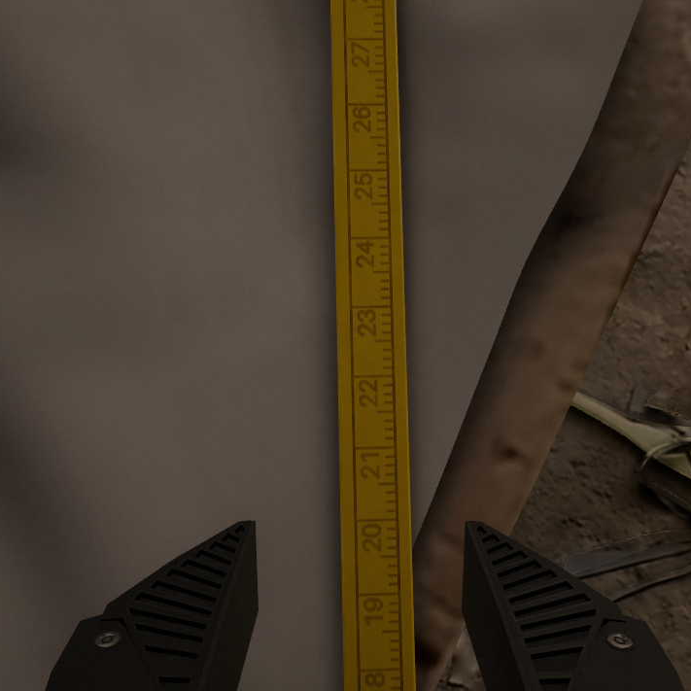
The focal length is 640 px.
Can you tell how far the yellow ruler at <377, 244> is from the camera? [millimetres]
I'd estimate 237 mm.
Who is nearer to the camera, the spot at pixel <88, 421> or the spot at pixel <559, 601>?
It looks like the spot at pixel <559, 601> is nearer.
Please tell me the depth of the spot at pixel <356, 70> as seen from the camera. [millimetres]
Somewhere near 243 mm.
At what distance from the camera does the spot at pixel <259, 457> appear? [millimetres]
About 238 mm.
Give me the depth of the spot at pixel <186, 251>. [millimetres]
I'd say 246 mm.
The spot at pixel <143, 15> — depth? [millimetres]
About 259 mm from the camera.
Give me the depth of the spot at pixel <125, 4>. [millimetres]
The camera is 258 mm from the spot at pixel <125, 4>.
